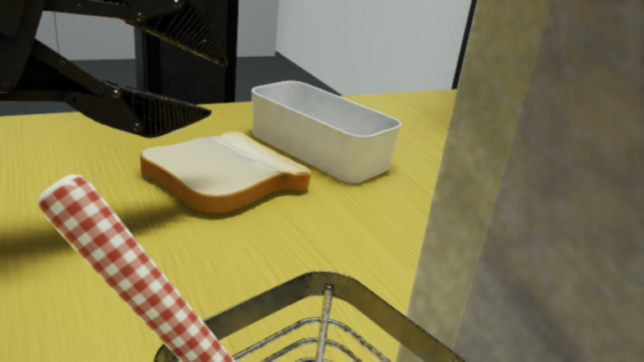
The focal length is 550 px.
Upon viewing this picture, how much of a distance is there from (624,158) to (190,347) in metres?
0.117

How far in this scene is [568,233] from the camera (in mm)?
144

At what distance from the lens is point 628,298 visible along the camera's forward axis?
131mm

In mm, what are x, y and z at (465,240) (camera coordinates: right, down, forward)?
(48, 20, 181)

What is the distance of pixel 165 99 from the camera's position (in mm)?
350

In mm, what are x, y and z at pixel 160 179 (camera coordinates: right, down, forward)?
(-129, -1, 436)

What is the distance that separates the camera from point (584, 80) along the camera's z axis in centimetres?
13.5

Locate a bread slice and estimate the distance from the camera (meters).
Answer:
(229, 183), 0.417 meters

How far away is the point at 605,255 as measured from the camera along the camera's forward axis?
135mm

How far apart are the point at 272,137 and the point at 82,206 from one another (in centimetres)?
40.0

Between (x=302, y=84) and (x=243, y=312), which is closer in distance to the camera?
(x=243, y=312)

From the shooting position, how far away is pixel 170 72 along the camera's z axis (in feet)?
2.797

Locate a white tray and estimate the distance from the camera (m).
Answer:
(306,131), 0.495 m

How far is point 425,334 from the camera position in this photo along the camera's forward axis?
0.168 m

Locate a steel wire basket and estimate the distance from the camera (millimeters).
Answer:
(249,312), 174 millimeters

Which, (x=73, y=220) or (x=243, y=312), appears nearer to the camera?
(x=73, y=220)

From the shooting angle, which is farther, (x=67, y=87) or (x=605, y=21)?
(x=67, y=87)

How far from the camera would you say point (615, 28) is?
0.126 meters

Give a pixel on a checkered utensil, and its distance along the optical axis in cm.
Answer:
(122, 269), 13.8 cm

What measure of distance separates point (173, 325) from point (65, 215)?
3.9cm

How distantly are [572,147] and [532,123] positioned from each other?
1.4 cm
